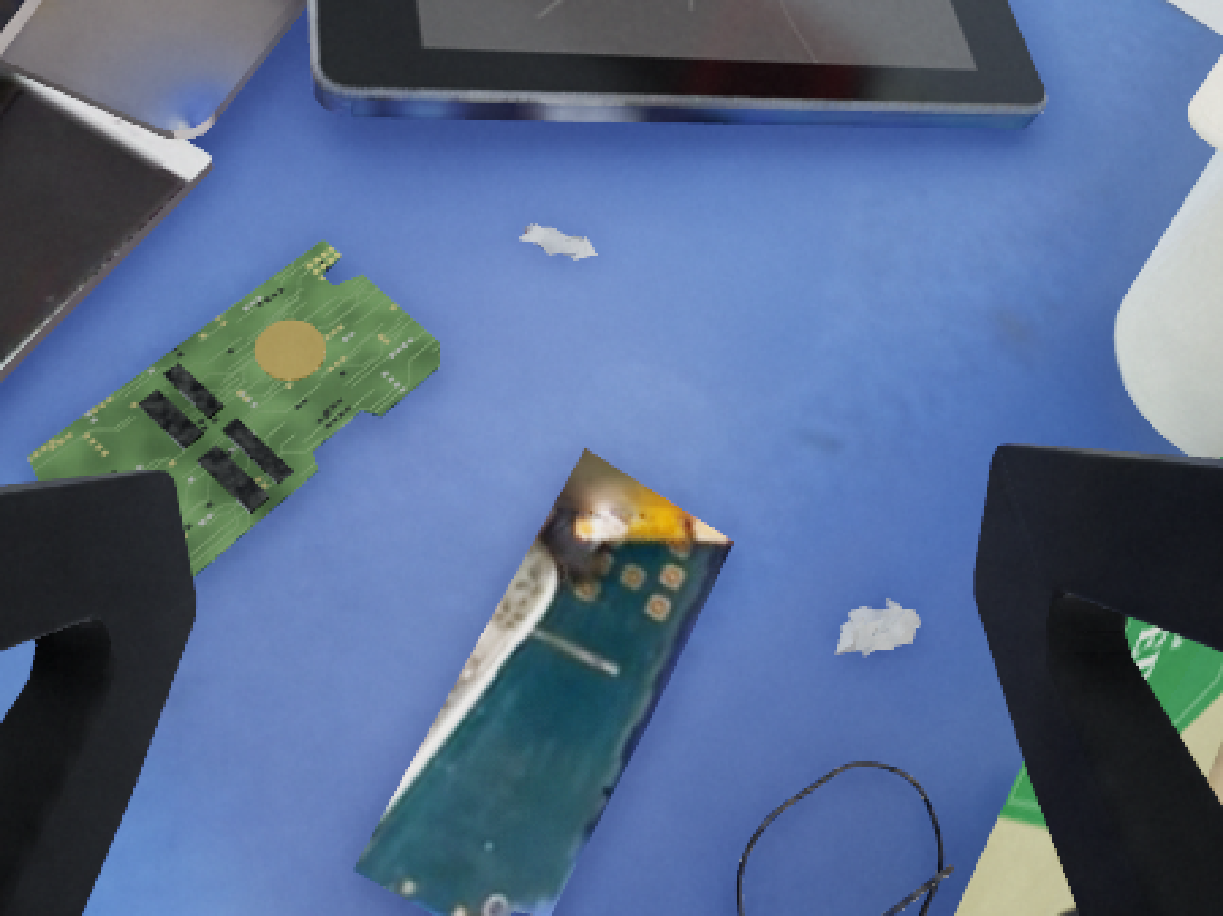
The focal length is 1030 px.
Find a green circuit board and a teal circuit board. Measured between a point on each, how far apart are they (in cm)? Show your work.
Green circuit board: at (294, 373), depth ≈ 22.4 cm
Teal circuit board: at (580, 675), depth ≈ 20.9 cm
Difference in the image plane ≈ 8.8 cm
Depth difference = 22.4 - 20.9 = 1.5 cm
Total distance = √(difference in the image plane² + depth difference²) = √(8.8² + 1.5²) = 8.9 cm
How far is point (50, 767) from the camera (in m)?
0.071
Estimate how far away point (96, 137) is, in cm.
23.8
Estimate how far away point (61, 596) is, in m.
0.070
